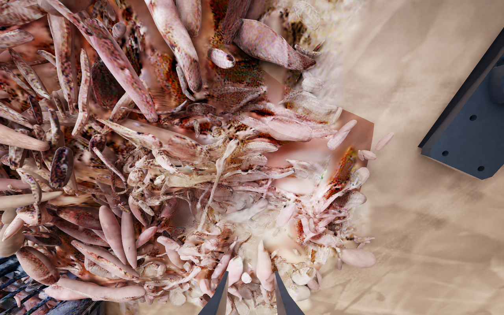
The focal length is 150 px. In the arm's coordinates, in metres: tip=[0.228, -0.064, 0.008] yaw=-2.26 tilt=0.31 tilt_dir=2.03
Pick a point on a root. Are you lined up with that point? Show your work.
Root: pixel (264, 275)
Where the gripper would land: (258, 225)
Offset right in the picture ≈ 0.010 m
Offset up in the picture ≈ -0.073 m
Picture right, in the arm's axes = (cos(yaw), sin(yaw)) = (cos(-2.26), sin(-2.26)) = (-0.636, -0.772)
Picture up, in the arm's axes = (-sin(yaw), cos(yaw)) = (0.772, -0.636)
Move = offset right * picture right + offset up * picture up = 0.010 * (-0.636, -0.772) + (-0.073) * (0.772, -0.636) = (-0.063, 0.039) m
New position = tip + move = (0.228, -0.064) + (-0.063, 0.039) = (0.165, -0.025) m
Length of the move = sqrt((-0.063)^2 + 0.039^2) = 0.074 m
Lined up (within 0.02 m)? 0.074 >= 0.02, so no
